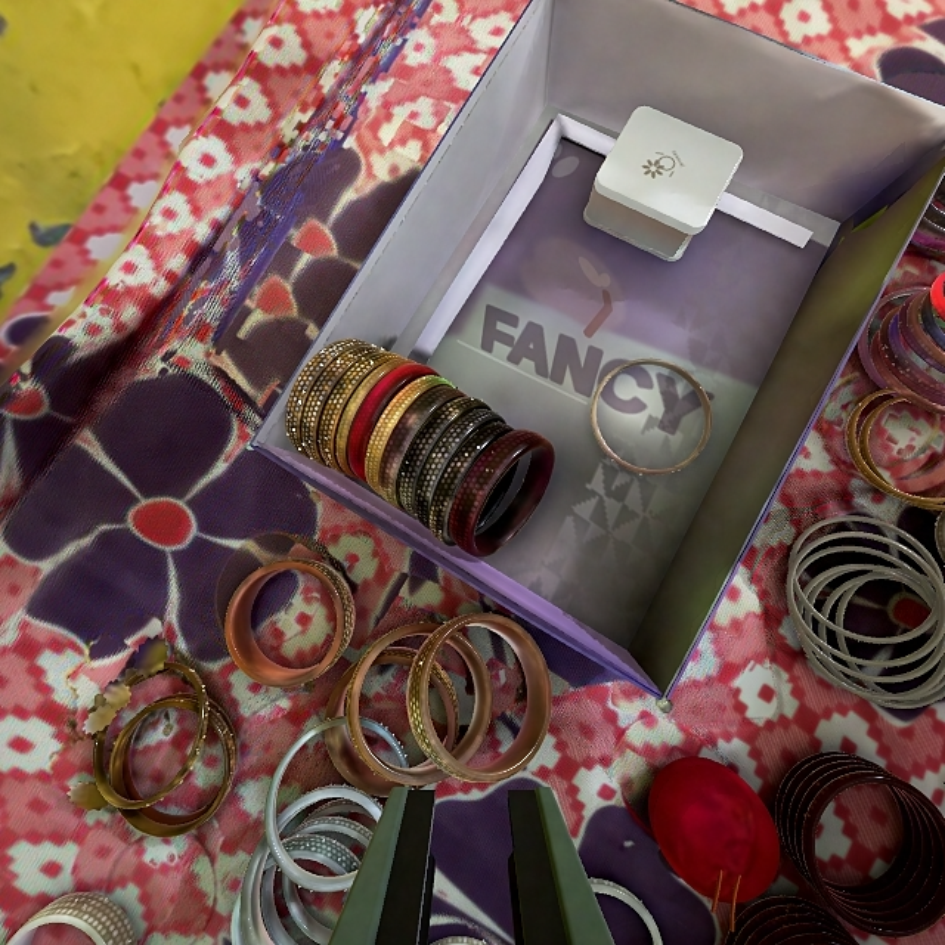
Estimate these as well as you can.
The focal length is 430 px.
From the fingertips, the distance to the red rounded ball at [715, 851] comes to 13.7 centimetres.
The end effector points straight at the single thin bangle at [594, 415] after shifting 6.8 centimetres right and 13.6 centimetres up.
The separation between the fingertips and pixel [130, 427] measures 28.2 centimetres.
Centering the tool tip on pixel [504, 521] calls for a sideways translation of 1.8 centimetres right.
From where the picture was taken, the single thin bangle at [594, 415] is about 24.0 centimetres away.
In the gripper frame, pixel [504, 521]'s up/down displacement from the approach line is 7.7 centimetres up.
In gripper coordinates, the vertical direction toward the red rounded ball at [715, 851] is down.
